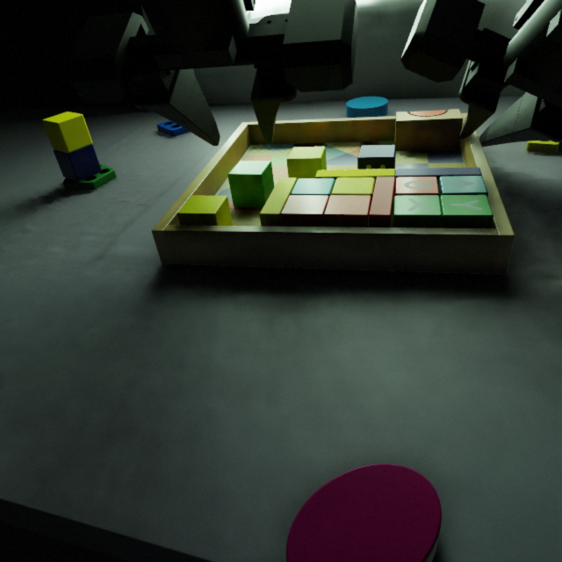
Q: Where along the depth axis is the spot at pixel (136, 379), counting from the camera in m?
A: 0.249 m
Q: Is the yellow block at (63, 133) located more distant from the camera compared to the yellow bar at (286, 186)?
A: yes
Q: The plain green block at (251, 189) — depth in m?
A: 0.377 m
